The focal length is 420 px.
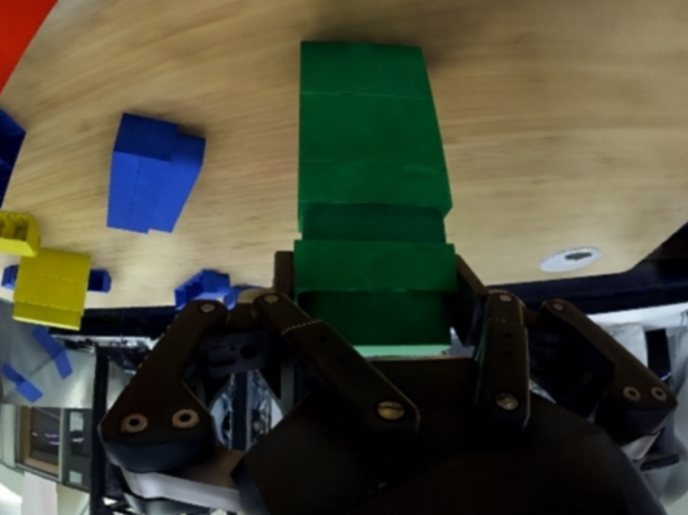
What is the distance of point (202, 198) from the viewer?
34.7 cm

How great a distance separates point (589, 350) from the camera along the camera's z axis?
108 mm

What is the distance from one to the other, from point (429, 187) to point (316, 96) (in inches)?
2.57

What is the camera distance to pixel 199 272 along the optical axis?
529mm

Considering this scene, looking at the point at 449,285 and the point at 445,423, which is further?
the point at 449,285

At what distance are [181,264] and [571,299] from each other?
693mm

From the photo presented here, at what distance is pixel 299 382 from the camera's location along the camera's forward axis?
0.334 ft

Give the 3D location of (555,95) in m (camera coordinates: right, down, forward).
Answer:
(0.137, -0.101, 0.229)

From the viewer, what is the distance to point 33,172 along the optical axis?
27.8 cm

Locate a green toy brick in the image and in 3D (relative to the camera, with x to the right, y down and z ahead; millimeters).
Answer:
(364, 202), at (8, -22, 163)

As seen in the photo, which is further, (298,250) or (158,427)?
(298,250)

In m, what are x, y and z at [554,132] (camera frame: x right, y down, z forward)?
(0.152, -0.088, 0.265)

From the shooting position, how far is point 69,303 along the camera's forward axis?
435mm

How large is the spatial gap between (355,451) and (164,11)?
0.200 m

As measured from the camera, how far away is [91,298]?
683 mm

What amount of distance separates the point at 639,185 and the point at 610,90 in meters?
0.160

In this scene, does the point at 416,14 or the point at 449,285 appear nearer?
the point at 449,285

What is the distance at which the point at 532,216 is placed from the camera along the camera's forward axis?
396 mm
